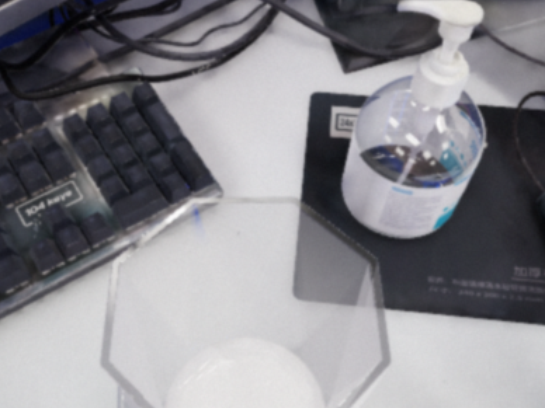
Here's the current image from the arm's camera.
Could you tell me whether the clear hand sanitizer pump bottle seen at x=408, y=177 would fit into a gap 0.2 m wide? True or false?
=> true
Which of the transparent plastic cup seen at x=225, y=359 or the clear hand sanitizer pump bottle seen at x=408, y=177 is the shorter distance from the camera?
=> the transparent plastic cup
